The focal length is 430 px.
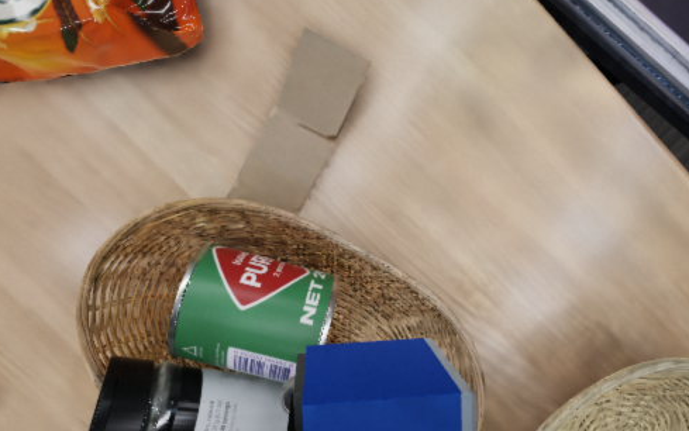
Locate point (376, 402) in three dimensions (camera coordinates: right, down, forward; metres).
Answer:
(0.010, 0.056, 0.124)

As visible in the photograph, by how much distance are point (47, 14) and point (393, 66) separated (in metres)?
0.188

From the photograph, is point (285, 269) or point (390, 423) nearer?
point (390, 423)

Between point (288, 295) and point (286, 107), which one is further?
point (286, 107)

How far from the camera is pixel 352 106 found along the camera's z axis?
10.59 inches

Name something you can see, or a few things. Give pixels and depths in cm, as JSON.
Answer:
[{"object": "brown cardboard strip", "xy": [298, 137], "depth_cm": 26.7}]

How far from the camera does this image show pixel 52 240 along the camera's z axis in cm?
28.1

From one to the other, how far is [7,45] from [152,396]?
7.86 inches

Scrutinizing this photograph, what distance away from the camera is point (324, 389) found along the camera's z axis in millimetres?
132

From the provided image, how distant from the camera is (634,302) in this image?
273 mm

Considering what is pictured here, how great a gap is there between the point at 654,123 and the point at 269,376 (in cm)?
142.4

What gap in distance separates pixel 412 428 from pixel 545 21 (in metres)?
0.249

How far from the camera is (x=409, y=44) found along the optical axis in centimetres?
26.5

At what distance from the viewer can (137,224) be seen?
219 millimetres

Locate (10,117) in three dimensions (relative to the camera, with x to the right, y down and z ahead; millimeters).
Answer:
(-209, -60, 275)

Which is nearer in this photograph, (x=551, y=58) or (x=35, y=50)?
(x=35, y=50)

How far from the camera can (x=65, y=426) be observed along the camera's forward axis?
0.291 meters

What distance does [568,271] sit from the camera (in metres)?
0.273
